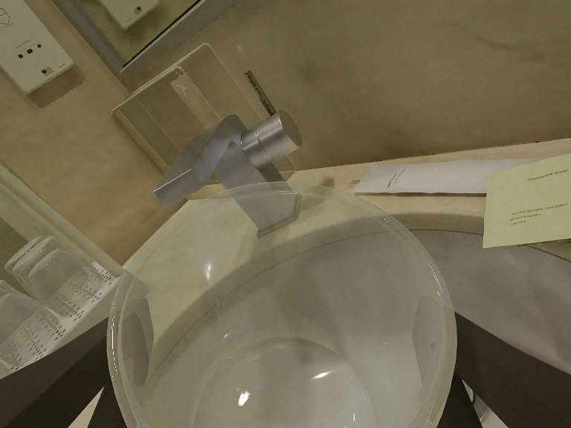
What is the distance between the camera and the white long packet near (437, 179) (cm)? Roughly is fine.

About 35 centimeters.

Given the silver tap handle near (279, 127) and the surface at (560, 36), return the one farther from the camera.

It's the silver tap handle near (279, 127).

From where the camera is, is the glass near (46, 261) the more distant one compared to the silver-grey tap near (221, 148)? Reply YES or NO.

YES

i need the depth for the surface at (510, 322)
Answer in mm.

Depth: 361 millimeters.

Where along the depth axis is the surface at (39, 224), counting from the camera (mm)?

I'd estimate 625 millimeters.

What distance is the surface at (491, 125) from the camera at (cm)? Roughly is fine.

Roughly 35 centimeters.

